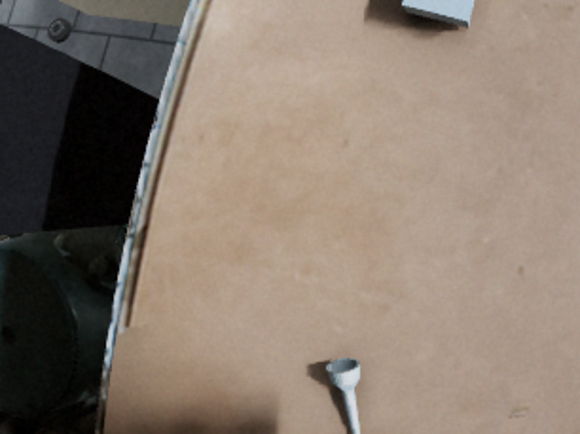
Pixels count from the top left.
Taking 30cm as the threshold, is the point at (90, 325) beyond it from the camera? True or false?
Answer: true
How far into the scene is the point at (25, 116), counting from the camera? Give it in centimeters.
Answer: around 33.9cm
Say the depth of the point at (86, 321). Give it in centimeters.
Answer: around 72.2cm
